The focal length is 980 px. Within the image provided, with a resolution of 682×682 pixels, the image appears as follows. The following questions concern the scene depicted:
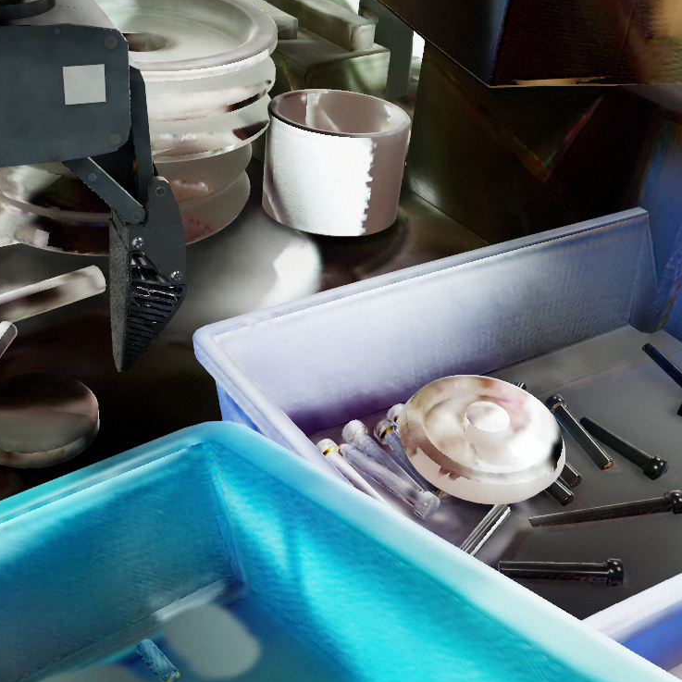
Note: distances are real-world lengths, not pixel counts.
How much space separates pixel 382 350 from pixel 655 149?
18.2cm

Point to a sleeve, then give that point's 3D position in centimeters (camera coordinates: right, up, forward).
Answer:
(354, 182), at (0.8, 9.4, 58.4)

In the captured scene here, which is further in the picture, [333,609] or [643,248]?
[643,248]

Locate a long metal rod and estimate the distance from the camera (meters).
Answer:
(77,289), 0.526 meters

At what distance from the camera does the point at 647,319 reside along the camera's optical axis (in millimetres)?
541

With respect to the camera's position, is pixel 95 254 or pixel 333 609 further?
pixel 95 254

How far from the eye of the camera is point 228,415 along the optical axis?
0.414 m

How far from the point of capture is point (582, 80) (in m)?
0.510

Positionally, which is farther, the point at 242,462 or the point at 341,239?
the point at 341,239

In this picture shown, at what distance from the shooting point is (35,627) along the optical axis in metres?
0.310

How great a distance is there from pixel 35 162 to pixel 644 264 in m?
0.330

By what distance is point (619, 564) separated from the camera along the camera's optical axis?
0.388 metres

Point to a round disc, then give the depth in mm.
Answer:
(61, 431), 429 mm

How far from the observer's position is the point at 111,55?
336 mm

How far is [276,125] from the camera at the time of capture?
581mm

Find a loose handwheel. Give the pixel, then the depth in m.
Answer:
[501, 452], 0.418 m

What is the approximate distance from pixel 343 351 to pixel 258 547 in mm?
141

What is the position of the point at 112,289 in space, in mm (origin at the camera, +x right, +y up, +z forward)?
(-100, 23, 430)

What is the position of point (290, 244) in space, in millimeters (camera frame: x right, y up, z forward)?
(-32, 60, 610)

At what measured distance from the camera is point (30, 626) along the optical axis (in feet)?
1.014

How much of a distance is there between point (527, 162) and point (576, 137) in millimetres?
42

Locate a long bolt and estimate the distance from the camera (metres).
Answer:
[592, 573], 0.388 metres
